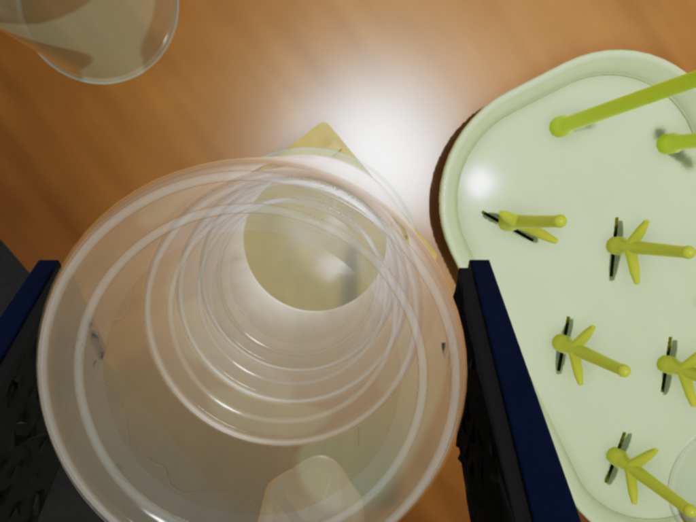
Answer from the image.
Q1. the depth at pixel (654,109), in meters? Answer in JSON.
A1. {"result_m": 0.32}

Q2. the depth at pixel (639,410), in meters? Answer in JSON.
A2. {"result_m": 0.34}

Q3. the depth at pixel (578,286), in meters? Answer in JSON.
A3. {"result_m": 0.33}

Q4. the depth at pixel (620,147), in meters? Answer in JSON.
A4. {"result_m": 0.32}

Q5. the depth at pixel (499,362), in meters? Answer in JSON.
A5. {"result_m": 0.09}

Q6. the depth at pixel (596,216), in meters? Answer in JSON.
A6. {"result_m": 0.32}

